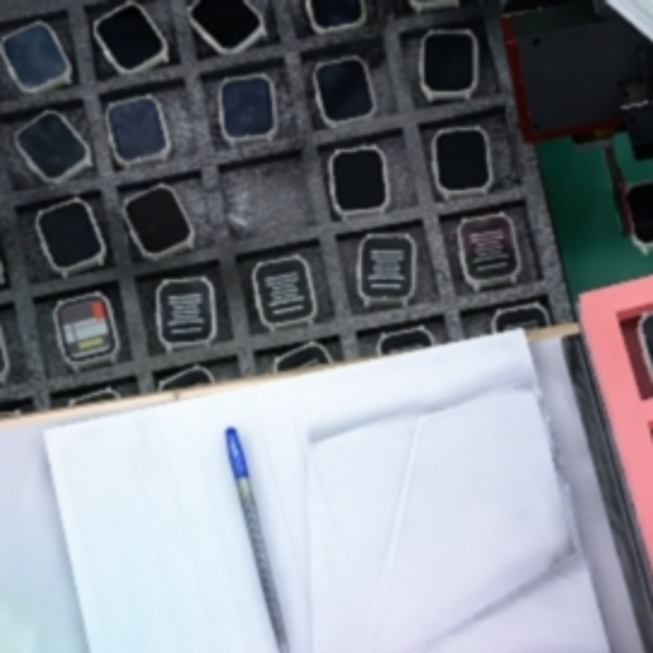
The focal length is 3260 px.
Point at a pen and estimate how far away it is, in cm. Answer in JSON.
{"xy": [251, 526], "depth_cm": 191.0}
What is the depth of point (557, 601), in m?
1.900
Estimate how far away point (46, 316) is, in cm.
217.8
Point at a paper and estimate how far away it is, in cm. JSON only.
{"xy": [475, 521], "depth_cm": 191.0}
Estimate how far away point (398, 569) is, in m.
1.905
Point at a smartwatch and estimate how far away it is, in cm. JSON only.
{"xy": [646, 198], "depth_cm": 220.8}
